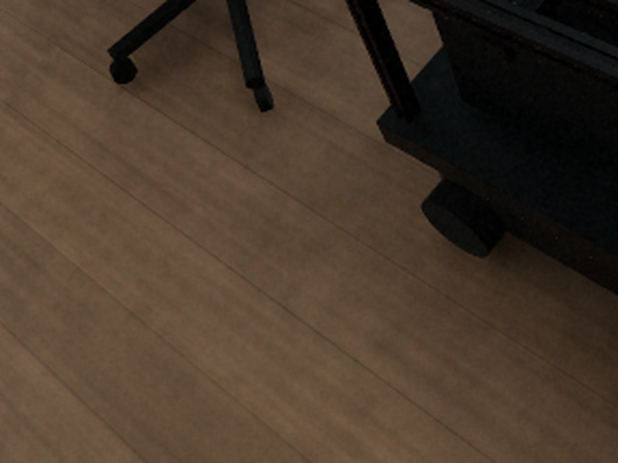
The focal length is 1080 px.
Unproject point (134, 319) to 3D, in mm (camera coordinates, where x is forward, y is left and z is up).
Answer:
(2014, 328, -166)

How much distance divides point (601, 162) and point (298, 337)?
0.621 meters

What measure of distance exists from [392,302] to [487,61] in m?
0.498

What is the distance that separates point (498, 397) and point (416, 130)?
441 millimetres

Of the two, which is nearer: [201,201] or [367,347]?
[367,347]

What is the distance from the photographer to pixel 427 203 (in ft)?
5.872

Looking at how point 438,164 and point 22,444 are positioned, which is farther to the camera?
point 22,444

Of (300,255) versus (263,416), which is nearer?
(263,416)

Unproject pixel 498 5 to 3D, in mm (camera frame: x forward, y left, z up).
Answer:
(1089, -190, 227)

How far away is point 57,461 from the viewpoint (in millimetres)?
1913

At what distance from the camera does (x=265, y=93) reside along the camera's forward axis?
2119mm

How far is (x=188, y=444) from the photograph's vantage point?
1.845 m

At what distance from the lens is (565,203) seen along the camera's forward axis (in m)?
1.556

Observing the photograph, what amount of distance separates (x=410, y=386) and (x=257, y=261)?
0.396 meters

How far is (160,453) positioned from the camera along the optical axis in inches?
73.01

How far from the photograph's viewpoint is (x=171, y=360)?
1.942m

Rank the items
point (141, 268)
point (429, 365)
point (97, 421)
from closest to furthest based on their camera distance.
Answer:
point (429, 365) → point (97, 421) → point (141, 268)

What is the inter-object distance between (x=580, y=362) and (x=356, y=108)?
68.3 cm

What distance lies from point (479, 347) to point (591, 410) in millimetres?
206

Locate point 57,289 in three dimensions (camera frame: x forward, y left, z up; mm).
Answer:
(2112, 497, -115)

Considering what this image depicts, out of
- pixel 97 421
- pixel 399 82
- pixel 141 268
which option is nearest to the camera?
pixel 399 82

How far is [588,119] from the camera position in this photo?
4.793 ft

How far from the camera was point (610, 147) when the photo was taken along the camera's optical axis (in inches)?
58.37
